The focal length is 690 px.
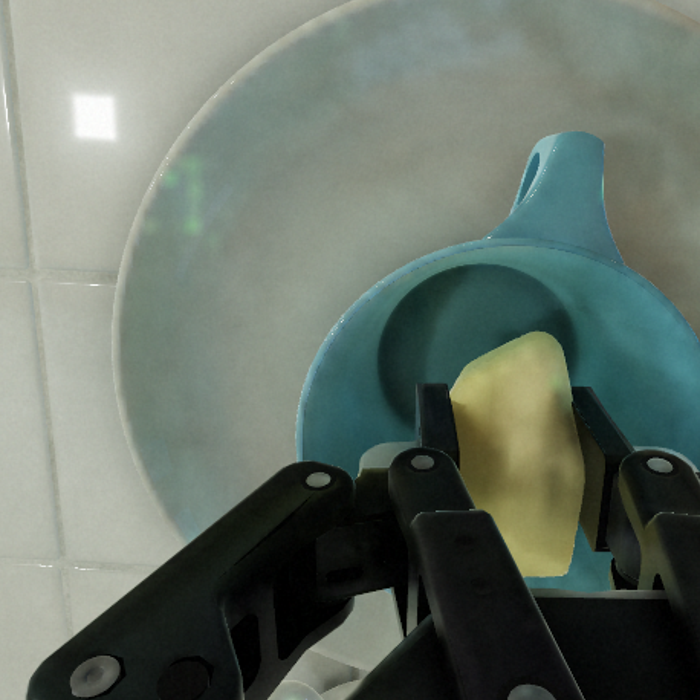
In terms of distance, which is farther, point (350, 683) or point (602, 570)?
point (350, 683)

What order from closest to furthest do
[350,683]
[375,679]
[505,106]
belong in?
[375,679]
[505,106]
[350,683]

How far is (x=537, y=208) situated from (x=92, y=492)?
0.635 feet

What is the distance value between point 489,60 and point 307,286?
0.086 meters

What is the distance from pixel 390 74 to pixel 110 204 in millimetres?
98

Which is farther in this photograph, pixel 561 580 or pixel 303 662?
pixel 303 662

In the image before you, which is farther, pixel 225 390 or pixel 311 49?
pixel 225 390

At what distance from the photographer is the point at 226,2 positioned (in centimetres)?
20.3

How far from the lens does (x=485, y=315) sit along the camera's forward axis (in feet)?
0.703

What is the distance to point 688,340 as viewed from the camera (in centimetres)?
15.0

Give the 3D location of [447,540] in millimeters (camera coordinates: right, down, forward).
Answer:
(13, 26, 94)

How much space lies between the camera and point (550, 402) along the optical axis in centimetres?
14.8

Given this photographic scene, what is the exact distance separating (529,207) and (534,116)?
0.069 m

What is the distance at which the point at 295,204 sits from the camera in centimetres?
21.1

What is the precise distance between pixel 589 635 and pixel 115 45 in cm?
20.3

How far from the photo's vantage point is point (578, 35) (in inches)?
7.07

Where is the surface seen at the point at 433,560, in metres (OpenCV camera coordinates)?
(0.011, 0.027, 0.090)

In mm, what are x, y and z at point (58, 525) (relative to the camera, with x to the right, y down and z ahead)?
(-107, 65, 264)

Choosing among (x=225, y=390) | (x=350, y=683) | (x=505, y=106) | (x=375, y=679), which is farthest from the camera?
(x=350, y=683)

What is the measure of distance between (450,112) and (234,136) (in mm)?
62

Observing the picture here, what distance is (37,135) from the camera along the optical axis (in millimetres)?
219

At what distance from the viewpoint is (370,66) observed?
0.621 ft

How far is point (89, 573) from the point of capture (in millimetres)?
270
